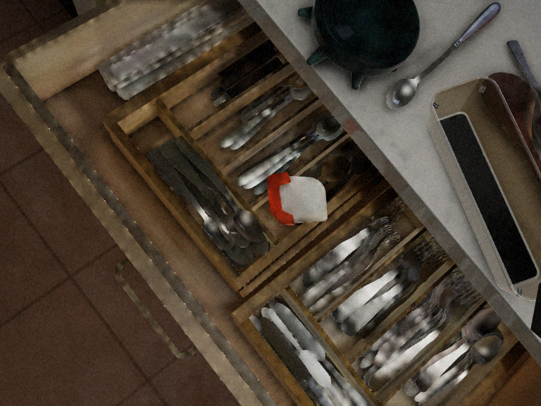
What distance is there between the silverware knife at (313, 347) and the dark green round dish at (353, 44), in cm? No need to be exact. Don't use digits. Thirty-nine centimetres.
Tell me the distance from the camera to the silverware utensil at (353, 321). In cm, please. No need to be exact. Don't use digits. Sixty-eight centimetres.
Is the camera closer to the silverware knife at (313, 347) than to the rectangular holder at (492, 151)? No.
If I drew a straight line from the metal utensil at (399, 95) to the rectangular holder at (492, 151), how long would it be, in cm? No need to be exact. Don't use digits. Twelve centimetres.
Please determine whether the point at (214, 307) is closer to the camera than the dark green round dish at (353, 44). No.
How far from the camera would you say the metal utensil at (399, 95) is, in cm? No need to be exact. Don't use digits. Fifty-seven centimetres.
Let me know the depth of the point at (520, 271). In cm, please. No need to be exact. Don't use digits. Fifty-two centimetres.
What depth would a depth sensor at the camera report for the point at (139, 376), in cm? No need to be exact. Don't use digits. One hundred thirty centimetres.
